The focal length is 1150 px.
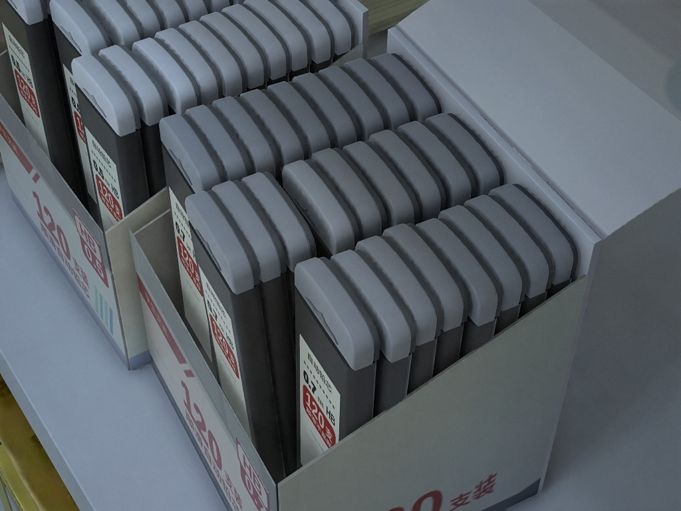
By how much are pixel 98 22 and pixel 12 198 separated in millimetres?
130

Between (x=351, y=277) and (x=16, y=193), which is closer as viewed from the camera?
(x=351, y=277)

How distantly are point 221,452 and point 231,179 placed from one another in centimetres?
8.5

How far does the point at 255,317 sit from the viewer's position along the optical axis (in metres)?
0.31

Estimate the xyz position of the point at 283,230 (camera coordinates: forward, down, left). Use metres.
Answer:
(0.302, -0.007, 0.015)

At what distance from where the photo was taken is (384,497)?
32.9 cm

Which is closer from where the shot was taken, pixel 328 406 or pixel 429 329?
pixel 429 329

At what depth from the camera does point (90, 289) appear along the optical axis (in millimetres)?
412

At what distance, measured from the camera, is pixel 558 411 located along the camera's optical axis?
1.135 ft

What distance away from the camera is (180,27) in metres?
0.37

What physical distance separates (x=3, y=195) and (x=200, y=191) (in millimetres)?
192

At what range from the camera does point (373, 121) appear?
0.34 m

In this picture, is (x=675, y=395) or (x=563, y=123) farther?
(x=675, y=395)

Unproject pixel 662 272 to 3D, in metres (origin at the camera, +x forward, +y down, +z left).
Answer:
(0.451, 0.007, -0.126)

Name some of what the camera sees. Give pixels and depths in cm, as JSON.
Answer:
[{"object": "grey topped lead case", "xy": [326, 313], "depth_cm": 28.7}]

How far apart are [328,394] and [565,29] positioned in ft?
0.42

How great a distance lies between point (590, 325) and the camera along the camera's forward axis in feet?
1.41

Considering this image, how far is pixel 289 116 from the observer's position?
340mm
